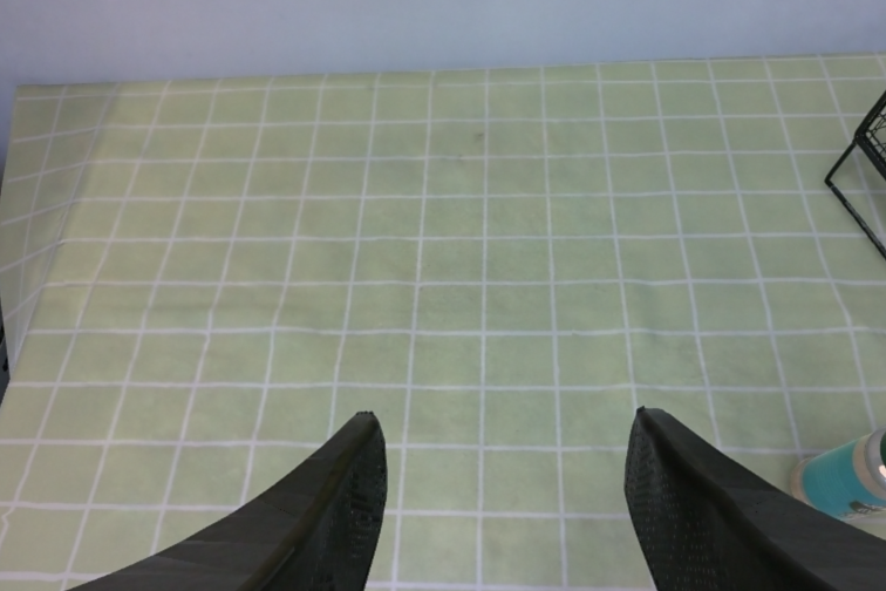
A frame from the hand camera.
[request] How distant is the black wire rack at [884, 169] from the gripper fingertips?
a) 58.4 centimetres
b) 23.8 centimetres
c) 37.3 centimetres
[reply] c)
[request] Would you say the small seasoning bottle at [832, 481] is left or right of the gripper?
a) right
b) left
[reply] a)
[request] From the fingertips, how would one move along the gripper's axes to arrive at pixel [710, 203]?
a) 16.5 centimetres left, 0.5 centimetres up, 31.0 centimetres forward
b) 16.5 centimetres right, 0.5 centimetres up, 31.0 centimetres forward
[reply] b)
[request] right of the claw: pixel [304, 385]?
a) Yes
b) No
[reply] b)
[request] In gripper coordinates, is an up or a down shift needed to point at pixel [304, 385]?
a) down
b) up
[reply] a)
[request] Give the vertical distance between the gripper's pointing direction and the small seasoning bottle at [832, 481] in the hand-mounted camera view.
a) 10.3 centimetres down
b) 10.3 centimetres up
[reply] a)
